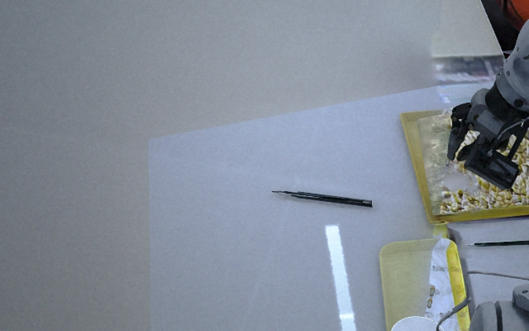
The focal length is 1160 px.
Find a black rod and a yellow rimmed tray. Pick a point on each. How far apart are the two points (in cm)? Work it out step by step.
Black rod: at (365, 204), depth ≈ 166.4 cm
Yellow rimmed tray: at (409, 134), depth ≈ 179.7 cm
Difference across the image ≈ 13.1 cm
Depth difference = 179.7 − 166.4 = 13.3 cm
Straight-line distance = √(difference across the image² + depth difference²) = √(13.1² + 13.3²) = 18.7 cm
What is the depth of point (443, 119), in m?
1.81
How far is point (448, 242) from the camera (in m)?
1.60
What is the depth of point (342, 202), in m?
1.67
